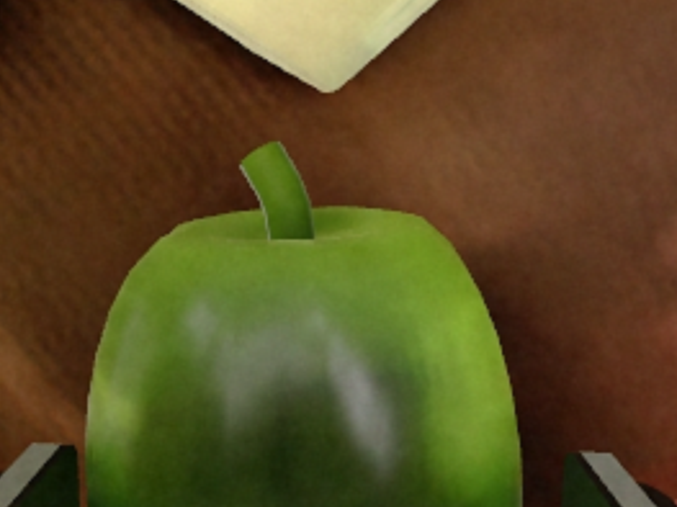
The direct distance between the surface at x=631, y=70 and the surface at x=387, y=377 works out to 10.3 centimetres.
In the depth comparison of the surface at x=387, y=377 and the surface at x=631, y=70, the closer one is the surface at x=387, y=377.
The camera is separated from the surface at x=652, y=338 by 19.0 centimetres.
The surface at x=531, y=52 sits 18.2 centimetres from the camera.
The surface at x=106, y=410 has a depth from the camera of 13.1 centimetres.
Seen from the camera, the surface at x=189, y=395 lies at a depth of 12.2 centimetres.
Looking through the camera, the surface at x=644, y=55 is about 17.9 centimetres away.
